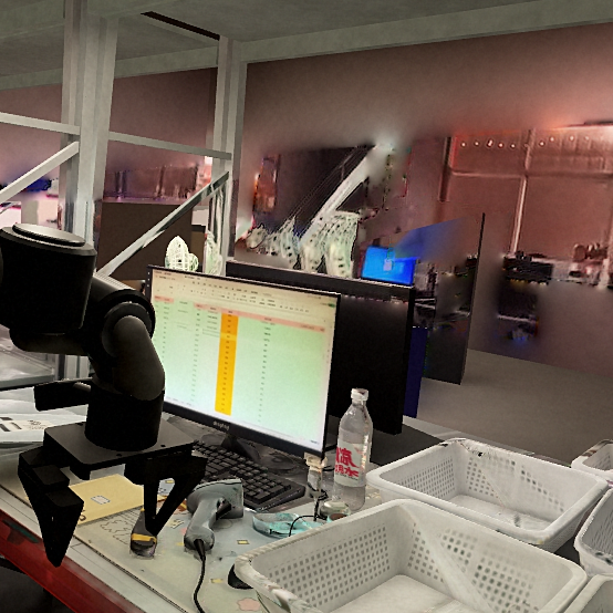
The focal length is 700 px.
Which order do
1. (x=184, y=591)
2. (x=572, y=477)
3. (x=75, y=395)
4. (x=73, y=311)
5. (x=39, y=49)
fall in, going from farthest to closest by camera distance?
(x=39, y=49) > (x=572, y=477) > (x=184, y=591) > (x=75, y=395) > (x=73, y=311)

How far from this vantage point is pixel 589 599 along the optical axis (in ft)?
2.820

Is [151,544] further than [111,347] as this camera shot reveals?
Yes

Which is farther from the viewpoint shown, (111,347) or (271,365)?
(271,365)

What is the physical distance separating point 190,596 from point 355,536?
25.0cm

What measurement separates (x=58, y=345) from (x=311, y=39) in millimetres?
1917

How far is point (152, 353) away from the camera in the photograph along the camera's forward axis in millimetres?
493

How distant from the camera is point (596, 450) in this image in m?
1.510

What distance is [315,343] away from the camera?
1337 millimetres

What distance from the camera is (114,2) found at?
182.7 cm

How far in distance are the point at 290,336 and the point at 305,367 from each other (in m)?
0.069

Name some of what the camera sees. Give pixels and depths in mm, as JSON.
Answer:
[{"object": "clear water bottle", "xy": [362, 427], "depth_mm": 1288}, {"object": "grey barcode scanner", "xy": [208, 501], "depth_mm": 1177}]

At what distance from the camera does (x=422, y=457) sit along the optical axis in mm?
1333

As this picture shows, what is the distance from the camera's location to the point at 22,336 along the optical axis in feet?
1.462

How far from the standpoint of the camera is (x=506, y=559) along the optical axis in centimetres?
99.7

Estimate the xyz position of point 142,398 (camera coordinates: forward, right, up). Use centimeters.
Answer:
(51.0, -12.2, -6.9)

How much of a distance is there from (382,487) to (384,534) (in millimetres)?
108

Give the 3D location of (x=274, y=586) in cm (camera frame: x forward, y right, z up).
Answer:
(80.3, -3.7, -32.7)
